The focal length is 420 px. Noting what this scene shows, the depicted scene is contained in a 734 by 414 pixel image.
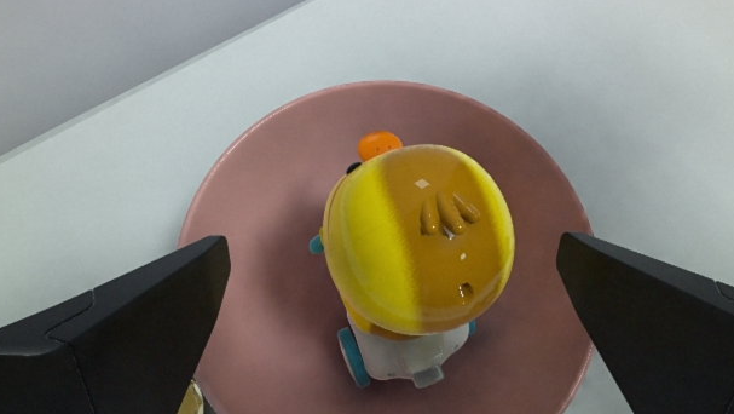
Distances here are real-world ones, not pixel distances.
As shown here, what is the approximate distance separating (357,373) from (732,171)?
24.9 cm

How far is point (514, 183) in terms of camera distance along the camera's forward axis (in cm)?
18.1

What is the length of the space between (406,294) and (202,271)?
0.147 feet

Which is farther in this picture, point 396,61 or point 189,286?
point 396,61

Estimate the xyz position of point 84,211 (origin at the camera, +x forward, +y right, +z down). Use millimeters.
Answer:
(232, -155, 2)

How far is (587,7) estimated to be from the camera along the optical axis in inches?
11.65

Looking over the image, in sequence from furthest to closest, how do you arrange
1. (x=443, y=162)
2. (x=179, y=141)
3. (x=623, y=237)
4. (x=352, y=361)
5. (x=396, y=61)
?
1. (x=396, y=61)
2. (x=179, y=141)
3. (x=623, y=237)
4. (x=352, y=361)
5. (x=443, y=162)

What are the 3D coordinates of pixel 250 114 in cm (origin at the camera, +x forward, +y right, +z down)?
(25.8, -7.1, -5.7)

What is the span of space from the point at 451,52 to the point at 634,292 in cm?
23.1

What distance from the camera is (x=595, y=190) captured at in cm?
23.8

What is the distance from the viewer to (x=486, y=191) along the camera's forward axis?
0.098 meters

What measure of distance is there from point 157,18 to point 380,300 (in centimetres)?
23.3

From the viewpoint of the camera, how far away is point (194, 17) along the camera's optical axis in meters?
0.258

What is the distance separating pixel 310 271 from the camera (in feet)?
0.690

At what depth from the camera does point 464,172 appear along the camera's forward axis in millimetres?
99

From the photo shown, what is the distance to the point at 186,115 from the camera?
10.12 inches

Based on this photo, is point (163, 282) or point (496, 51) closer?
point (163, 282)
